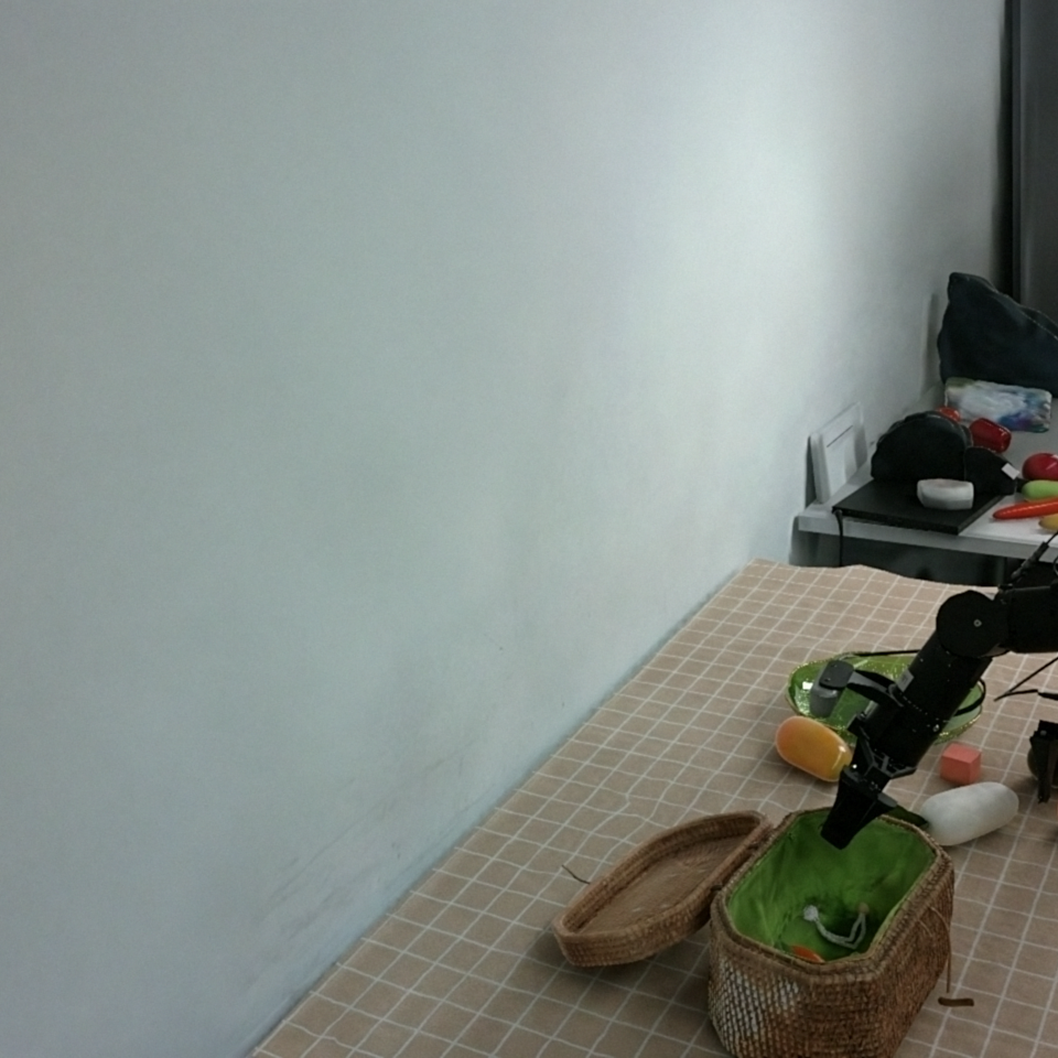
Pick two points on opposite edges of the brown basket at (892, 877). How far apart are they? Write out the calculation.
Real size ≈ 36.7 cm
Opposite edges: (553, 931), (949, 931)
Size in the image = 949 − 553 = 396 px
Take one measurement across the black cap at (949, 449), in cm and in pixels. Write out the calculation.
Real size ≈ 23.7 cm
Opposite edges: (878, 439), (1008, 459)
Size in the image = √((1008 − 878)² + (459 − 439)²) = 132 px
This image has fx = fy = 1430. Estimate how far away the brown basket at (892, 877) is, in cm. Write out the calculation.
Depth = focal length × real size / size in the image = 1430 × 36.7 / 396 = 132.5 cm
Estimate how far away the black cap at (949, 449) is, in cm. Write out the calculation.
Depth = focal length × real size / size in the image = 1430 × 23.7 / 132 = 256.8 cm
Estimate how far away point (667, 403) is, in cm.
207.2
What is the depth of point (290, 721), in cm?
136.5
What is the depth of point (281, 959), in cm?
140.2
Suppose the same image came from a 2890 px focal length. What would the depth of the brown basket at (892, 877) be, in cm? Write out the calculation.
Depth = focal length × real size / size in the image = 2890 × 36.7 / 396 = 267.8 cm
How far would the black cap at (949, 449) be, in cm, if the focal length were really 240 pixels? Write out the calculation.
Depth = focal length × real size / size in the image = 240 × 23.7 / 132 = 43.1 cm
